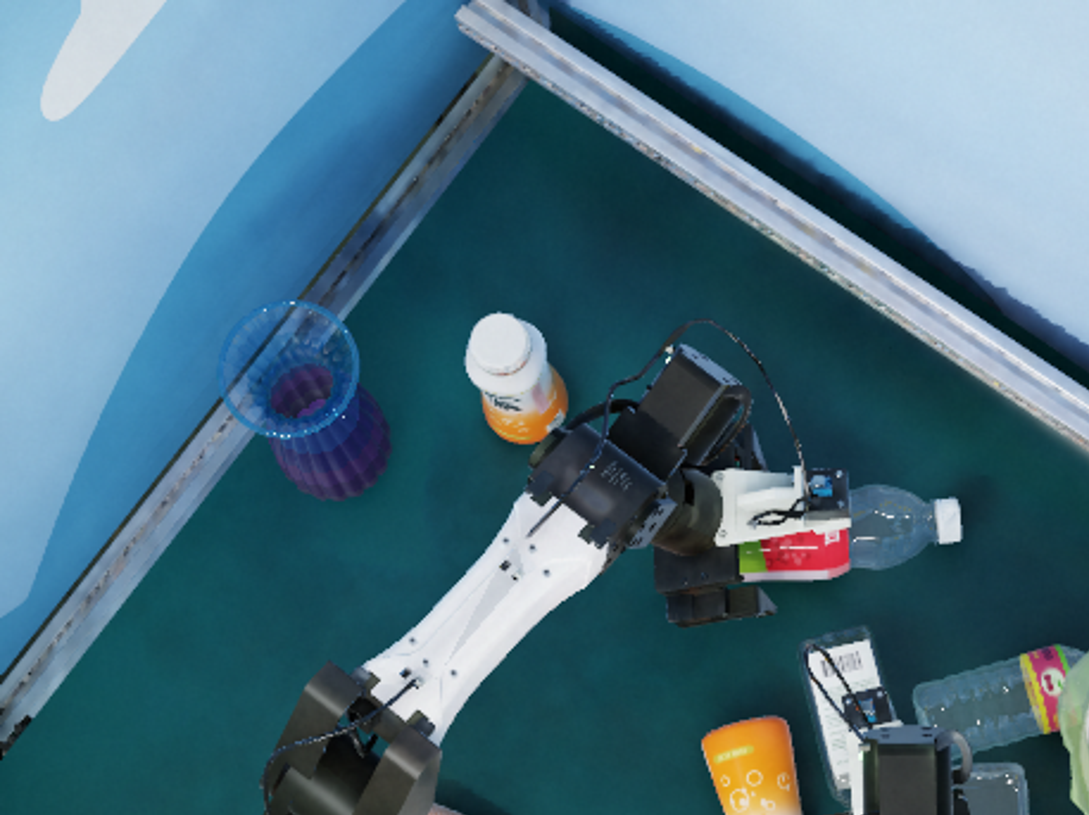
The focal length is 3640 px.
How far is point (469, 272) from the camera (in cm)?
266.5
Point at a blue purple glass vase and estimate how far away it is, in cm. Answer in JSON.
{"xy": [262, 381], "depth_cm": 246.0}
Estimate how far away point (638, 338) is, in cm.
264.2
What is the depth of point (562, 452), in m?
2.309
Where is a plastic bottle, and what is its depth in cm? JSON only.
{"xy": [754, 799], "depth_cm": 249.7}
